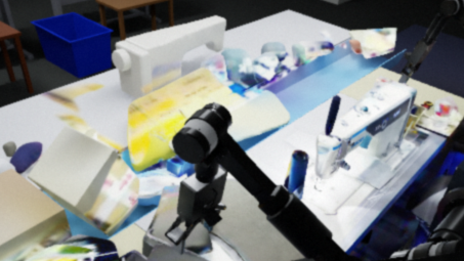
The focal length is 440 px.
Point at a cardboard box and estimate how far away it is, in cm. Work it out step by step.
Location: (109, 203)
Edge pixels: (48, 148), (133, 211)
Span in pixels = √((133 − 48)² + (211 − 148)²) = 106 px
Actual span ≈ 29.9 cm
Distance from the camera = focal length × actual span / span in pixels = 440 × 29.9 / 106 = 124.1 cm
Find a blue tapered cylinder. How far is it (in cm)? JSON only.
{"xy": [295, 178], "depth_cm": 140.6}
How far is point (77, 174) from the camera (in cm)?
118.6
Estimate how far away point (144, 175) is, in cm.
150.1
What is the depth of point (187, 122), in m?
0.701
